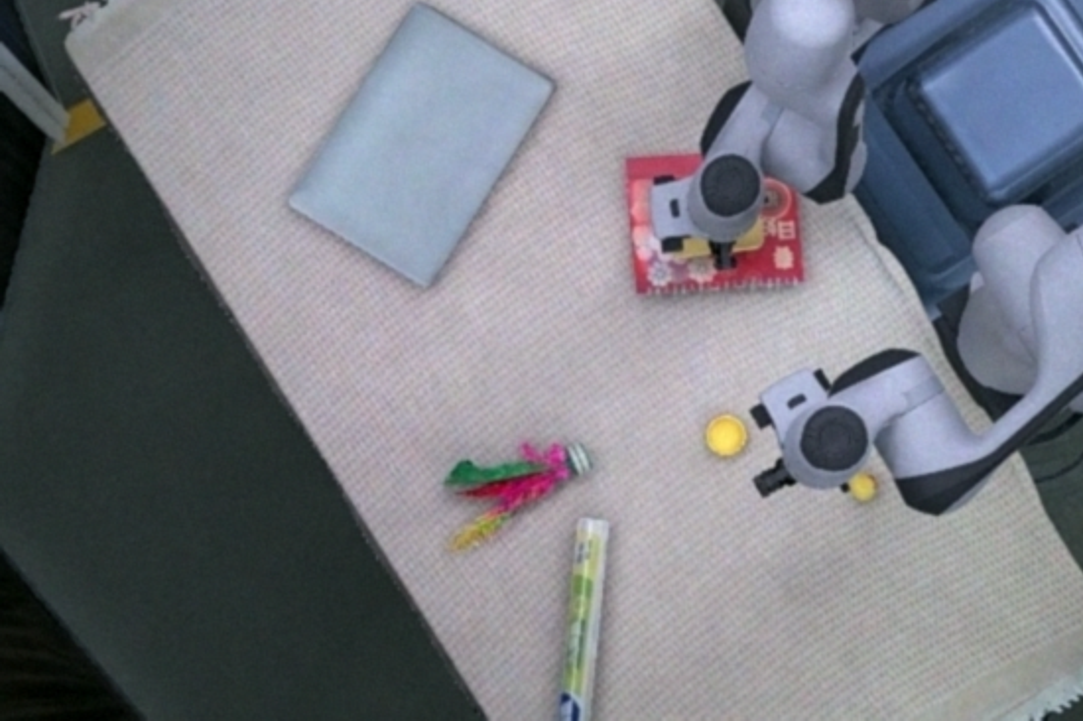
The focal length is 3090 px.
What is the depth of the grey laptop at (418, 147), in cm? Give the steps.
Physical span ≈ 30.8 cm
Opposite edges: (356, 247), (487, 39)
Span in the image = √((487 - 356)² + (247 - 39)²) = 246 px
Depth = focal length · physical span / span in the image = 3090 · 30.8 / 246 = 386.9 cm
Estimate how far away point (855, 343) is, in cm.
386.0
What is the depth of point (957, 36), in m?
3.96
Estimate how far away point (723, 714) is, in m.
3.80
